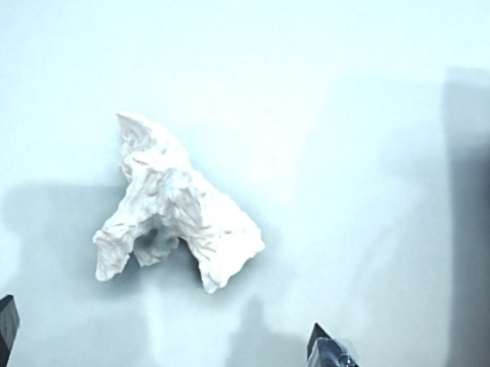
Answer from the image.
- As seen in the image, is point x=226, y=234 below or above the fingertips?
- above
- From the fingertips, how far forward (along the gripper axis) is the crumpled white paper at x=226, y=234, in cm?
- 4.1 cm
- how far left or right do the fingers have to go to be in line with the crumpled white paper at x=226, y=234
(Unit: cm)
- 2.0 cm to the right
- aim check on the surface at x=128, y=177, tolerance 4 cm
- yes
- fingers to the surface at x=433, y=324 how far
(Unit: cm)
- 12.4 cm
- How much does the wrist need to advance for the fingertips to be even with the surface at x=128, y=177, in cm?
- 6.4 cm
